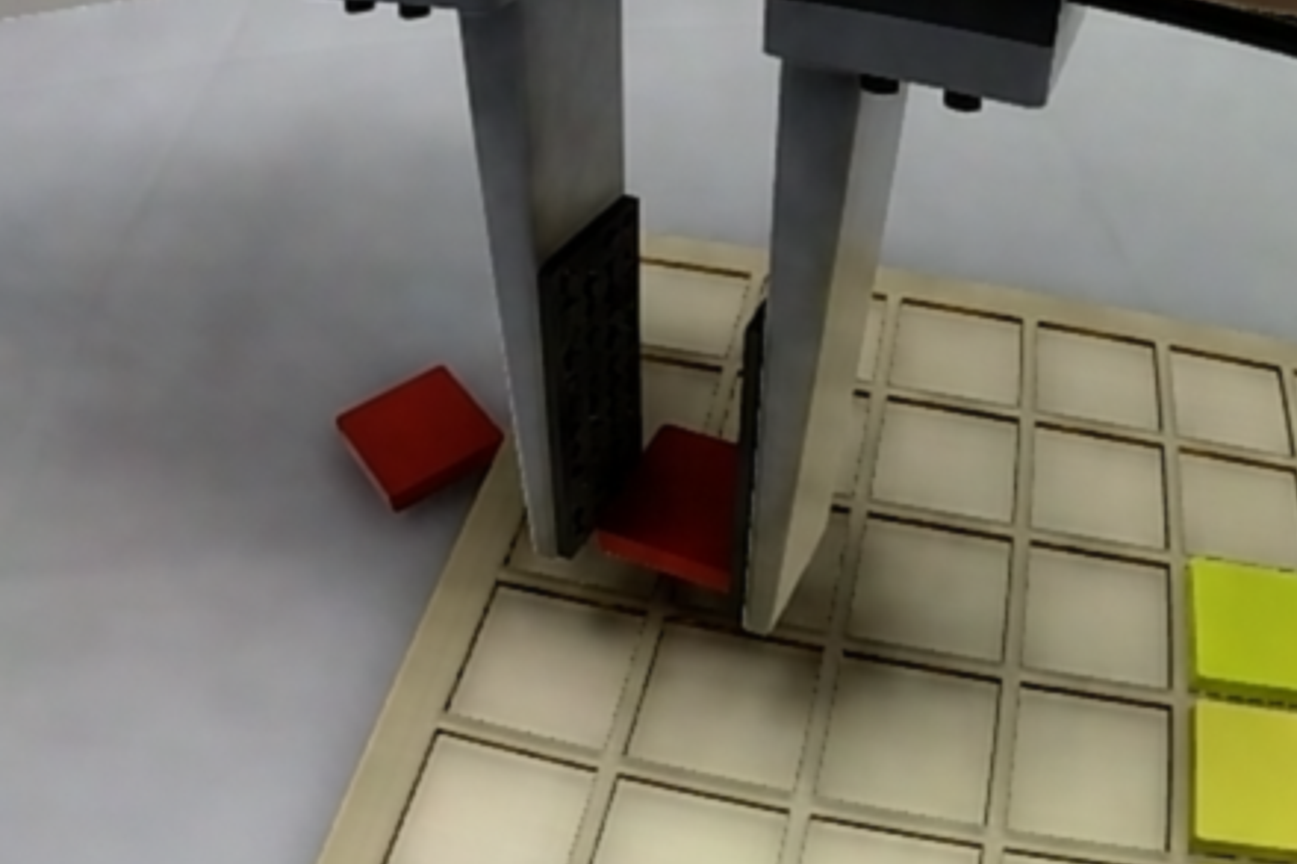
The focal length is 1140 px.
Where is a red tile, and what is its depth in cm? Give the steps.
Location: (384, 440)
Opposite edges: (363, 466), (480, 404)
Size in the image = √((480 − 363)² + (466 − 404)²) = 132 px
Physical size ≈ 2.6 cm
Depth = focal length × physical size / size in the image = 1140 × 2.6 / 132 = 22.5 cm
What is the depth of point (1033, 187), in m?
0.279
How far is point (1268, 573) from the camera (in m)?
0.184
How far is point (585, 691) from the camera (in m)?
0.179
